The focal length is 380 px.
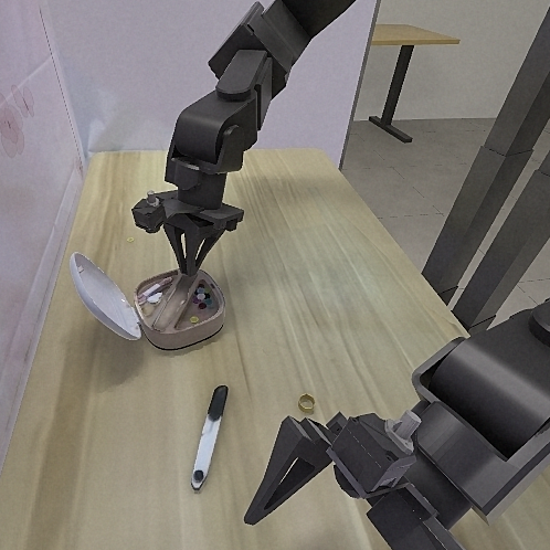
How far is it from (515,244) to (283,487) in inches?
22.76

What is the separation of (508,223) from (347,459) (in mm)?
620

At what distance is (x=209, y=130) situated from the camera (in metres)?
0.404

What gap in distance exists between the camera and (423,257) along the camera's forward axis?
6.455 ft

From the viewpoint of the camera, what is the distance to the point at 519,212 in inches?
25.21

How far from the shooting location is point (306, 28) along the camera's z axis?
2.070ft

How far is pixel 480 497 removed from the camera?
0.687ft

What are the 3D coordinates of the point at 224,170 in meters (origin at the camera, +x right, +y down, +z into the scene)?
(-0.060, -0.120, 0.428)

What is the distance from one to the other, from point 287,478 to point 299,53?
62.0 cm

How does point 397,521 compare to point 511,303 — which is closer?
point 397,521

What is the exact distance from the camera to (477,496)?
0.689 ft

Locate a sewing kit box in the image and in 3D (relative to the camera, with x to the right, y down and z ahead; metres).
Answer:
(99, 288), at (-0.230, 0.017, 0.479)

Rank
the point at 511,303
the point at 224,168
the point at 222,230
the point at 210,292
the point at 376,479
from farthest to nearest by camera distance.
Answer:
the point at 511,303, the point at 210,292, the point at 222,230, the point at 224,168, the point at 376,479

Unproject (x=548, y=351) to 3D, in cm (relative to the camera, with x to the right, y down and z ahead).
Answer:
(16.9, 4.7, 25.4)

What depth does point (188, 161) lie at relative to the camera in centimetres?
43.4

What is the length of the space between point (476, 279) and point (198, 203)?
559 millimetres

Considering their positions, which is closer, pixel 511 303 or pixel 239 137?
pixel 239 137

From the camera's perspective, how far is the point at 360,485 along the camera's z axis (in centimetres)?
17.1
